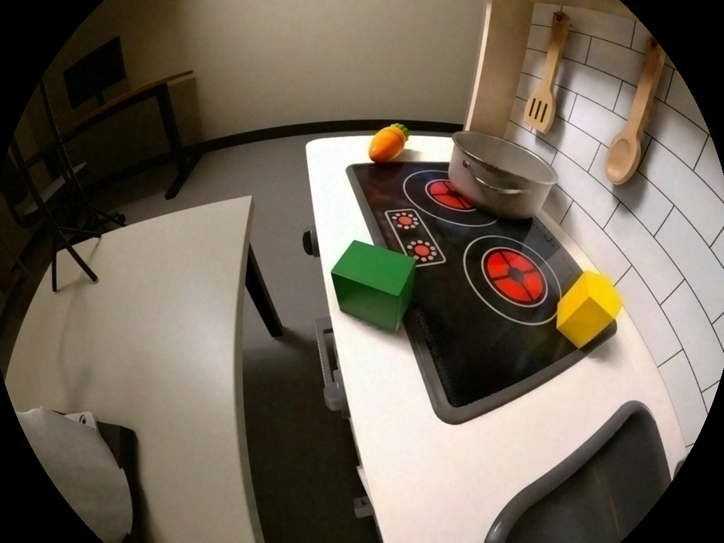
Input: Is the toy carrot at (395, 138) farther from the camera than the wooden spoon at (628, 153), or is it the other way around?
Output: The toy carrot is deeper.
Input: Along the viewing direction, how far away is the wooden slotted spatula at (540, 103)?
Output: I'd say 19.7 cm.
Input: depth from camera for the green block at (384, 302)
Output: That's 12.4 cm.
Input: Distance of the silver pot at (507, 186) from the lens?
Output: The silver pot at (507, 186) sits about 19.3 cm away.
